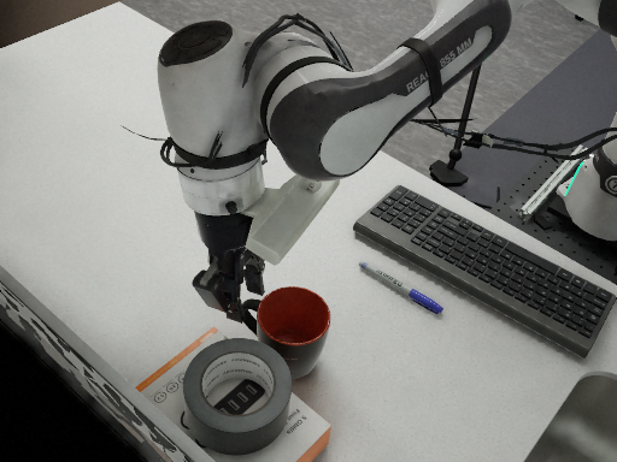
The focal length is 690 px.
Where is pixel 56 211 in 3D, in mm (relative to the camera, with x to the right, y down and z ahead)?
(-375, -30, 1027)

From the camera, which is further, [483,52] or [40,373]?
[40,373]

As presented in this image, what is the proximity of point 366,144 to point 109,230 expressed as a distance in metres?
0.53

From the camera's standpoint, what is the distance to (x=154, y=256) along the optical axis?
0.98m

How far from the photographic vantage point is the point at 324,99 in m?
0.59

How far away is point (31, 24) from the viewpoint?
0.45 metres

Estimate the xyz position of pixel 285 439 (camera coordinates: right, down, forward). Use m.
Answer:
(-0.026, 0.228, 0.753)

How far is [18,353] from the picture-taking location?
1101 mm

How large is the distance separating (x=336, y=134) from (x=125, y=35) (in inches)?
36.85

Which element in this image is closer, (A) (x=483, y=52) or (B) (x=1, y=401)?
(A) (x=483, y=52)

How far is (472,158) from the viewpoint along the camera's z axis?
1.41 m

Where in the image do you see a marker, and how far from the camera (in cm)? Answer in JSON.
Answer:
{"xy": [393, 283], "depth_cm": 96.8}

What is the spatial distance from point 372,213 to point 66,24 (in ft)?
2.57

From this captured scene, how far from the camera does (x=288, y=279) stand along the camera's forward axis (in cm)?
97.0

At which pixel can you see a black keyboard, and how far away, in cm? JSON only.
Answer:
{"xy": [445, 234], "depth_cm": 103.4}

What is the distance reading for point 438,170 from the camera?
4.437 ft

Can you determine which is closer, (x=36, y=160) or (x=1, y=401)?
(x=36, y=160)

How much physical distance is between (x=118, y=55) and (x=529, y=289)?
2.865 ft

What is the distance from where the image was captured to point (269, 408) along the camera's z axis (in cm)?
72.2
